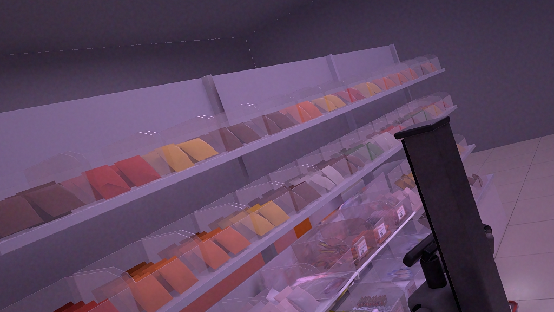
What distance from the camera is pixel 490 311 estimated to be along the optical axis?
133.0cm

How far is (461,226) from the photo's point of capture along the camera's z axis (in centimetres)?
131.4

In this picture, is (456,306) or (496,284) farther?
(456,306)

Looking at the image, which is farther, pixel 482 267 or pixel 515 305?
pixel 515 305

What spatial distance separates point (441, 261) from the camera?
5.266ft

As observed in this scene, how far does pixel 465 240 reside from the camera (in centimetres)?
132.0

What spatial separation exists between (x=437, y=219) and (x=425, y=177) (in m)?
0.13

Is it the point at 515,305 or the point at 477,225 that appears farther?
the point at 515,305

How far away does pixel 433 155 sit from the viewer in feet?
4.30

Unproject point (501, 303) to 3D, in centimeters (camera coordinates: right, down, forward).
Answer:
(65.2, 42.8, 136.3)

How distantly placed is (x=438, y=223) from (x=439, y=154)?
0.21 m

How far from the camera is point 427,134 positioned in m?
1.30

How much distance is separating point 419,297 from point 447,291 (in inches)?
3.45

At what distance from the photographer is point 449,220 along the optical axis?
1.34 metres

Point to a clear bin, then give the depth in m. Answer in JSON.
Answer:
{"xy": [391, 194], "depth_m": 2.504}

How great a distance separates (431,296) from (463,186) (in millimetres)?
358

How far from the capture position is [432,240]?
151.0 centimetres

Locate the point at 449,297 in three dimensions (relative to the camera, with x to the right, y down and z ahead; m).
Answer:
(0.532, 0.435, 1.450)
